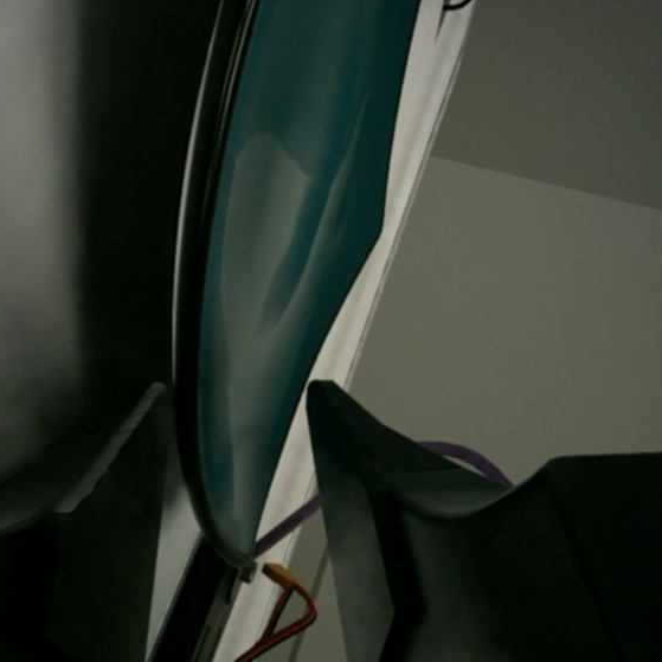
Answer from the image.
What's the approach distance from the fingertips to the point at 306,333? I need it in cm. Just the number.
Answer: 6.9
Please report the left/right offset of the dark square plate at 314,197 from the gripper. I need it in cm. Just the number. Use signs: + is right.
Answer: 2.6
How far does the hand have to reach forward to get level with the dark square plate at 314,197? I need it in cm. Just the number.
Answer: 8.2
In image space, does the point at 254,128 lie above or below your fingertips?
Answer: above
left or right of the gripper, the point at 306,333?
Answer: right
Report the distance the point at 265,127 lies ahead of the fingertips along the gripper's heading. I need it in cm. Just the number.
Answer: 3.7
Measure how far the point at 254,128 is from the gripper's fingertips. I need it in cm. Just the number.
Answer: 5.4
